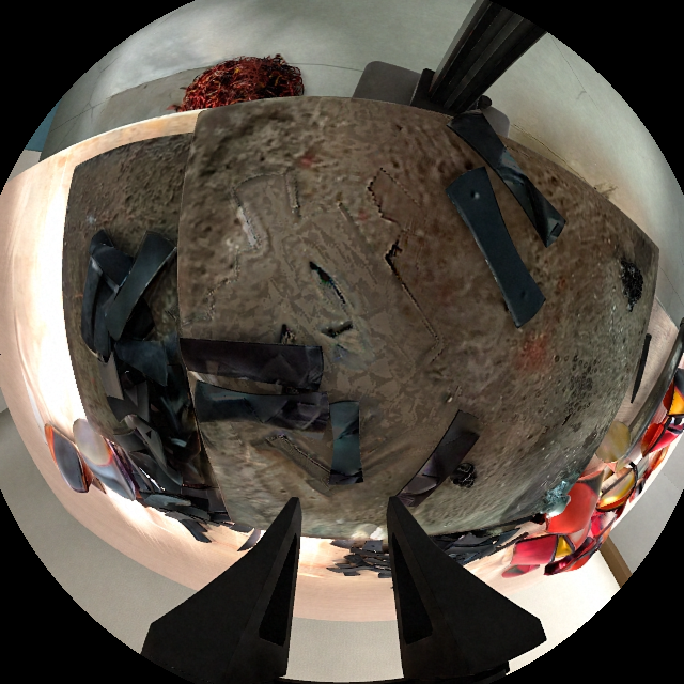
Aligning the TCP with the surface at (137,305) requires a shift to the left.
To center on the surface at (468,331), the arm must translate right.
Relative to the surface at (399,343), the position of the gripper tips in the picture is lower.
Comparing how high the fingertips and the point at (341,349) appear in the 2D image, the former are lower.
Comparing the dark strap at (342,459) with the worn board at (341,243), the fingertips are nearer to the dark strap.
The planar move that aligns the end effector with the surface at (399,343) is 1.9 centimetres right and 6.4 centimetres up.
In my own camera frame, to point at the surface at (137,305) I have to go up.
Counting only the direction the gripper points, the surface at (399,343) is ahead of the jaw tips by 2.0 centimetres.
